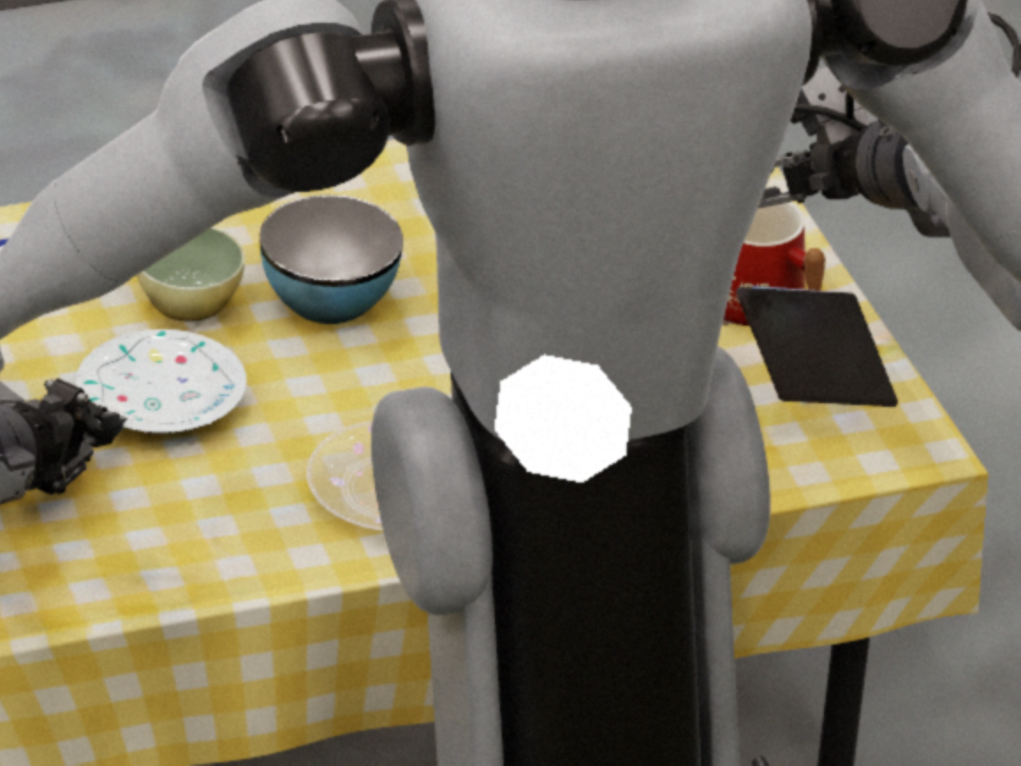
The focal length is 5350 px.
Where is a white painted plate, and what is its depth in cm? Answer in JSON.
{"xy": [157, 363], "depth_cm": 449.1}
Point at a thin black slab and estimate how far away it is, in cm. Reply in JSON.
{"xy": [815, 346], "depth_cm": 442.1}
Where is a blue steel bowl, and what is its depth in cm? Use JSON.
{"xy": [314, 268], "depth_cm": 460.2}
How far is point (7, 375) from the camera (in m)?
4.489
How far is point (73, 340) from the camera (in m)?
4.532
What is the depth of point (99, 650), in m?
4.237
